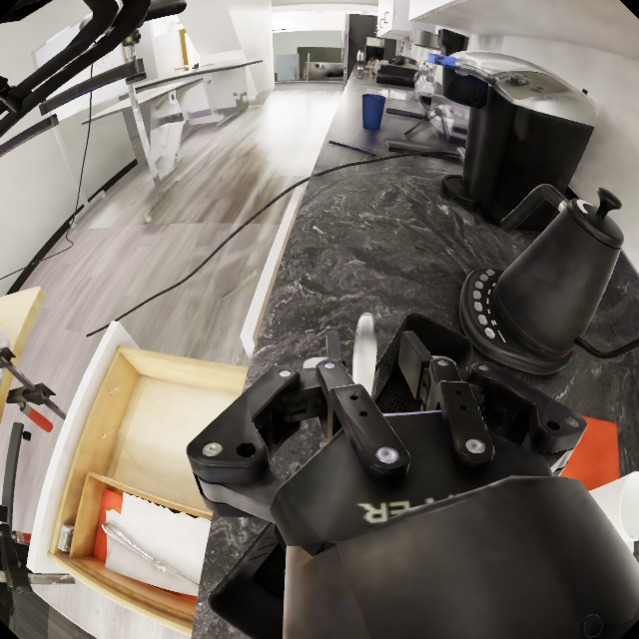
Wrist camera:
Estimate the camera's range to the black electric kettle at column 554, row 313.
1. 11.8cm
2. 25.9cm
3. 8.0cm
4. 17.5cm
2
If you measured straight from the black electric kettle at column 554, row 313 to the butter knife at column 121, row 537 with a ruler, what would you get?
1. 34.7cm
2. 63.4cm
2
Compare the depth of the spot at pixel column 391, row 317 and the spot at pixel column 248, row 398. Which is farther?
1. the spot at pixel column 248, row 398
2. the spot at pixel column 391, row 317
2
Given the spot at pixel column 628, row 275 and the spot at pixel column 550, row 88, return the one closer to the camera.
1. the spot at pixel column 550, row 88
2. the spot at pixel column 628, row 275
1
Say the depth of the butter knife at column 121, row 537.
1. 29.1cm
2. 13.9cm
1
What's the distance from my viewpoint to the spot at pixel column 539, row 158?
1. 37.7cm
2. 52.8cm
1
